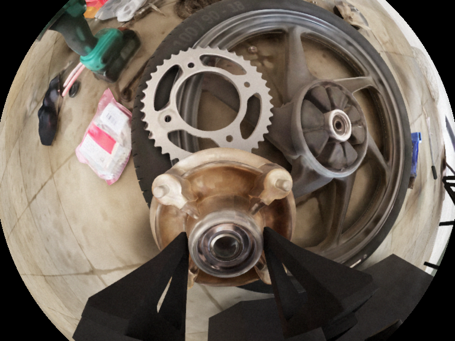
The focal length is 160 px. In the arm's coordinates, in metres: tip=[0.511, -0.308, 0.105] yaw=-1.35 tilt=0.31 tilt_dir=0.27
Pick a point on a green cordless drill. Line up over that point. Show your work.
Green cordless drill: at (112, 54)
Going straight down, the gripper lands at: (222, 191)
Offset right in the picture ~ -0.190 m
Offset up in the picture ~ 0.261 m
Picture right, in the arm's axes = (cos(yaw), sin(yaw)) = (cos(-1.35), sin(-1.35)) = (0.219, -0.976)
Picture up, in the arm's axes = (-sin(yaw), cos(yaw)) = (0.976, 0.219)
Move = offset right * picture right + offset up * picture up = -0.190 * (0.219, -0.976) + 0.261 * (0.976, 0.219) = (0.213, 0.243) m
Goal = tip + move = (0.511, -0.308) + (0.213, 0.243) = (0.724, -0.065) m
Length of the move = sqrt(0.213**2 + 0.243**2) = 0.323 m
Already lined up (within 0.02 m)? 0.323 >= 0.02, so no
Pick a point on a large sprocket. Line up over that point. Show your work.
Large sprocket: at (157, 129)
Going straight down, the gripper lands at: (222, 191)
Offset right in the picture ~ -0.071 m
Offset up in the picture ~ 0.091 m
Picture right, in the arm's axes = (cos(yaw), sin(yaw)) = (cos(-1.35), sin(-1.35)) = (0.219, -0.976)
Picture up, in the arm's axes = (-sin(yaw), cos(yaw)) = (0.976, 0.219)
Move = offset right * picture right + offset up * picture up = -0.071 * (0.219, -0.976) + 0.091 * (0.976, 0.219) = (0.073, 0.089) m
Goal = tip + move = (0.511, -0.308) + (0.073, 0.089) = (0.584, -0.219) m
Length of the move = sqrt(0.073**2 + 0.089**2) = 0.115 m
Already lined up (within 0.02 m)? 0.115 >= 0.02, so no
